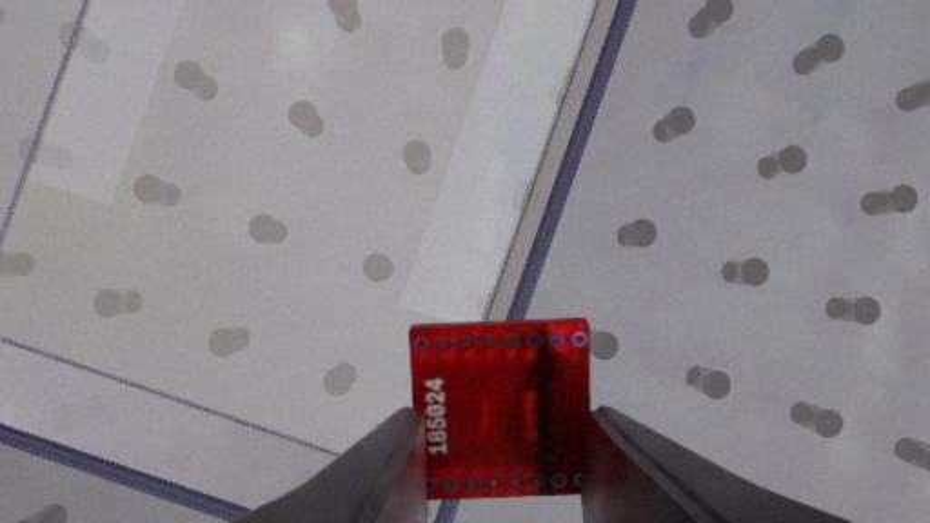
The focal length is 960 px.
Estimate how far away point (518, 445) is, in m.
0.107
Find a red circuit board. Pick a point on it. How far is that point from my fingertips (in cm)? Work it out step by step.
Where the fingertips would meet: at (496, 437), depth ~ 10.7 cm
Red circuit board: at (520, 374), depth ~ 10.5 cm
Ahead = object depth - fingertip depth = 10.5 - 10.7 = -0.2 cm
Right of the fingertips ~ 0.3 cm
Down from the fingertips ~ -0.7 cm
Straight-line distance = sqrt(ahead**2 + right**2 + down**2) = sqrt((-0.2)**2 + 0.3**2 + (-0.7)**2) = 0.8 cm
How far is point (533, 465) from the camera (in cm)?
10.8
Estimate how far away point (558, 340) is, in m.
0.104
